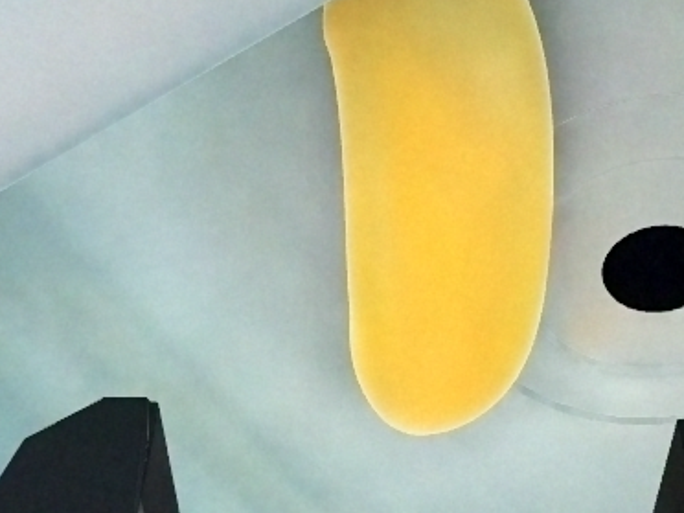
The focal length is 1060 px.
Compare the surface at 631,100 with the banana near 453,122: which one is closer to the camera?
[A] the banana near 453,122
[B] the surface at 631,100
=> [A]
Along the camera's depth axis, how much farther is the surface at 490,464 than the surface at 57,236?
[A] 0.026 m
[B] 0.039 m
=> [A]
distance camera the surface at 572,164
[A] 0.073 m
[B] 0.154 m
[C] 0.035 m
=> [B]
closer to camera: the surface at 148,17 or the surface at 280,291?
[A] the surface at 280,291
[B] the surface at 148,17
=> [B]
Between the banana near 453,122 and the surface at 280,291, what's the distance?
[A] 0.042 m
[B] 0.061 m
[C] 0.028 m
=> [B]
For the log: distance between the surface at 490,464 and the surface at 203,298?
[A] 0.111 m
[B] 0.199 m
[C] 0.034 m
[D] 0.062 m
=> [D]
How far does the camera sit from the surface at 203,298?
[A] 0.058 m
[B] 0.173 m
[C] 0.101 m
=> [B]
Tell me the distance between the surface at 572,164 and the surface at 57,236.
[A] 0.043 m
[B] 0.080 m
[C] 0.146 m
[D] 0.270 m
=> [B]
